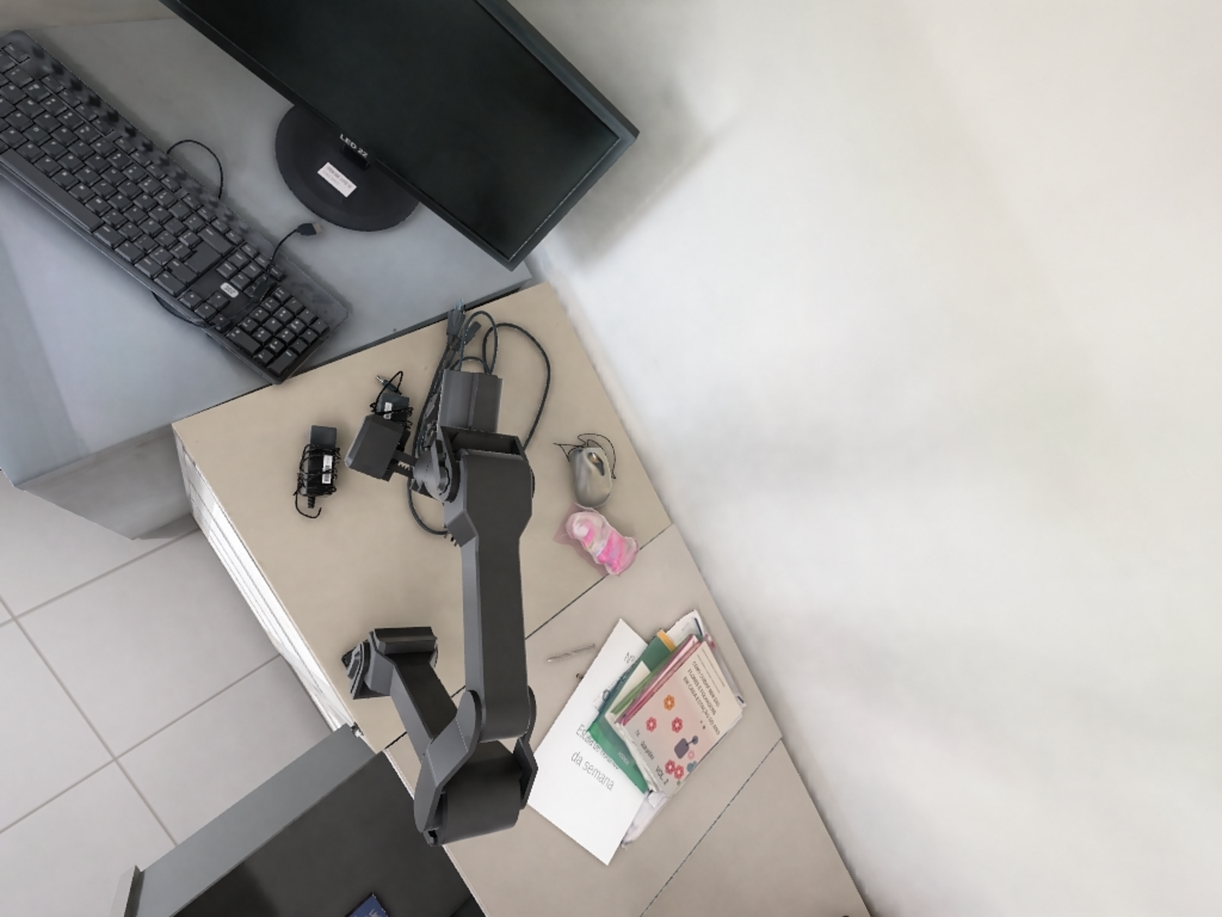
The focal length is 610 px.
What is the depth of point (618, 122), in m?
0.676
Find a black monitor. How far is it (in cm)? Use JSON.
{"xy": [492, 79], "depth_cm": 68.0}
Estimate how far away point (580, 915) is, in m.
0.910
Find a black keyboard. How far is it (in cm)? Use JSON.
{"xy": [38, 103], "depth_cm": 68.5}
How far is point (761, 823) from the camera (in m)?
1.127
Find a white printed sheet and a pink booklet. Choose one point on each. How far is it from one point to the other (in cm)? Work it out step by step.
White printed sheet: at (605, 799), depth ≈ 95.3 cm
Pink booklet: at (678, 748), depth ≈ 100.5 cm
Difference in the image plane ≈ 13.1 cm
Depth difference = 100.5 - 95.3 = 5.2 cm
Straight-line distance = √(difference in the image plane² + depth difference²) = √(13.1² + 5.2²) = 14.1 cm
